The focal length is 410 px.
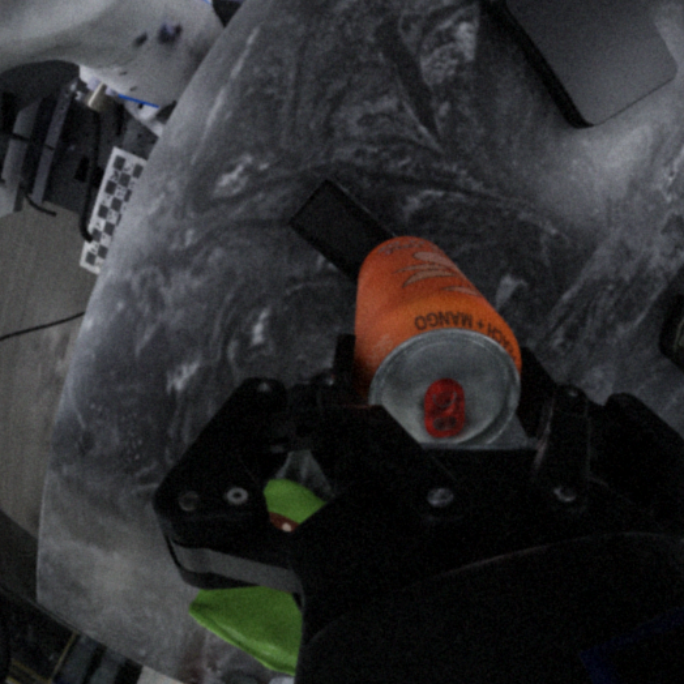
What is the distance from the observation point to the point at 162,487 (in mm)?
76

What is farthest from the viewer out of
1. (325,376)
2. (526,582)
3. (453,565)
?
(325,376)

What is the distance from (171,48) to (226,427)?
0.408 meters

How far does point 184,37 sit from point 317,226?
0.274 metres

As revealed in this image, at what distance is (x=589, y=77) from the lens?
8.99 inches

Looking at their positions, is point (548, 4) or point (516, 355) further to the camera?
point (548, 4)

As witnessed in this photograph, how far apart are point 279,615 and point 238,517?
279mm

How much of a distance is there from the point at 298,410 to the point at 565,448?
0.074 meters

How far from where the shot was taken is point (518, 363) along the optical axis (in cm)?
14.2

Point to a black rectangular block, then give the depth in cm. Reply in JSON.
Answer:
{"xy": [354, 227], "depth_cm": 28.8}

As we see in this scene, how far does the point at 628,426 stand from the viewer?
0.104 metres

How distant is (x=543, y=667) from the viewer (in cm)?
2.5

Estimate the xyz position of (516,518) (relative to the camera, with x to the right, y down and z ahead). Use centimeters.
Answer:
(3.5, 3.7, 7.4)

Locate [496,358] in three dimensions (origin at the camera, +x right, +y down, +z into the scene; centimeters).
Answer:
(5.3, 0.6, 13.5)

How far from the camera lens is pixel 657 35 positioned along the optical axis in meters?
0.202

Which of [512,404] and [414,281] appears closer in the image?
[512,404]

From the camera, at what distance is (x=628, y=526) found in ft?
0.222

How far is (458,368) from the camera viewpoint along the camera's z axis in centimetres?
13.7
